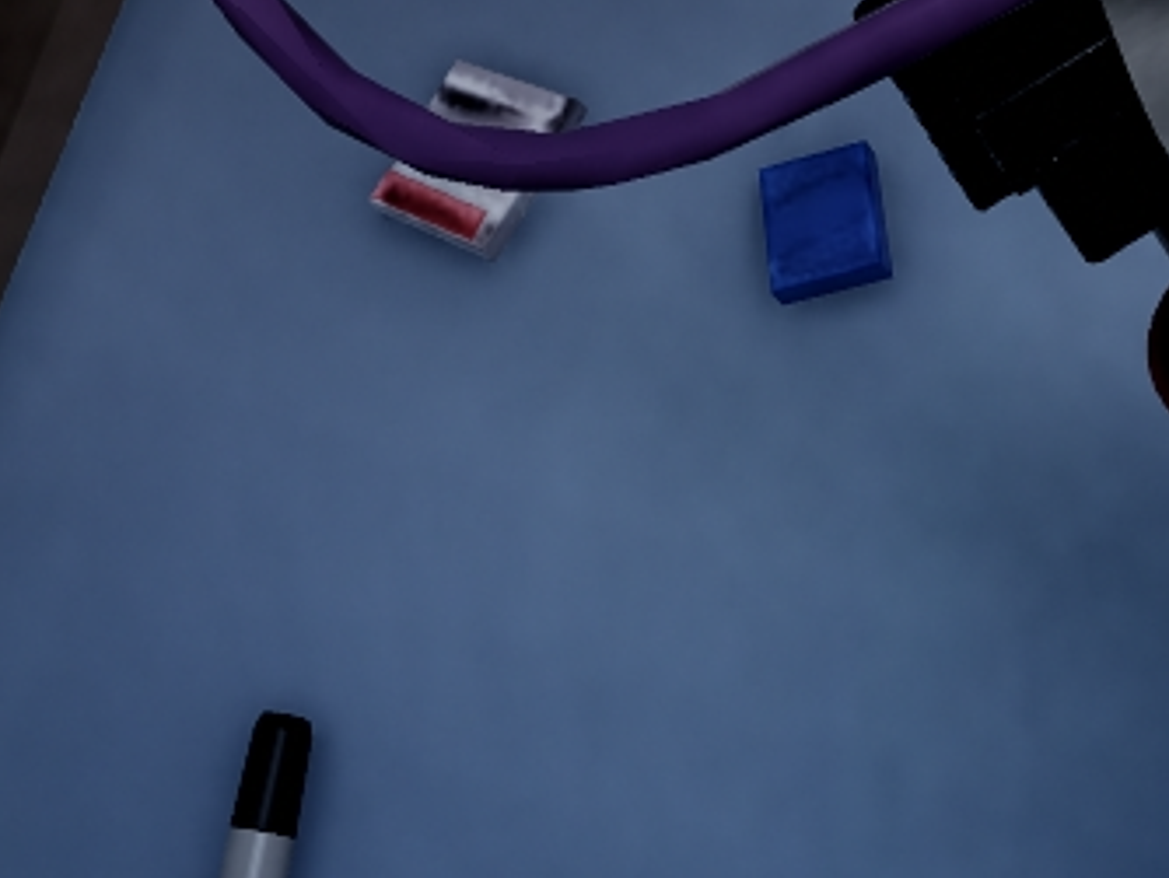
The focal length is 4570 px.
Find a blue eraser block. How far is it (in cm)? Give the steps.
Location: (838, 215)
Endpoints: (813, 153), (833, 293)
Size in the image = sqrt((833 - 813)^2 + (293 - 153)^2) = 141 px
Real size: about 3.5 cm
Depth = focal length * real size / size in the image = 4570 * 3.5 / 141 = 113.4 cm
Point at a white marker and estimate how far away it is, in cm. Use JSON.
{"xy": [250, 876], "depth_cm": 113.4}
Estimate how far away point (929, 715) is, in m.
1.133
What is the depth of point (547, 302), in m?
1.166
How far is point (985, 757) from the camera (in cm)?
113.0
